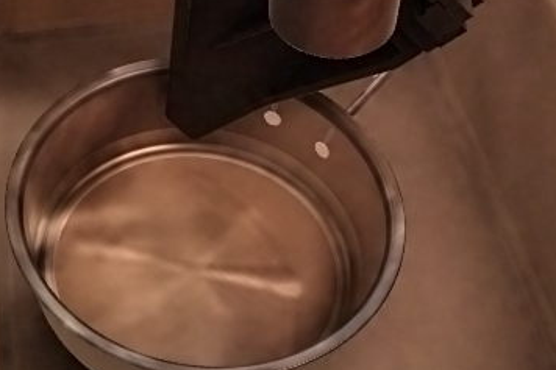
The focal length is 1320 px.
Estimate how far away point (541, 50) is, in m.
0.358
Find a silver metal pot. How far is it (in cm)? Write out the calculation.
Location: (142, 244)
Edges: (6, 223), (404, 244)
Span in the image = √((404 - 6)² + (244 - 223)²) = 399 px
True span ≈ 9.8 cm
Depth = focal length × true span / span in the image = 1320 × 9.8 / 399 = 32.4 cm
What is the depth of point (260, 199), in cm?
36.9
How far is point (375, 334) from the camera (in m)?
0.358
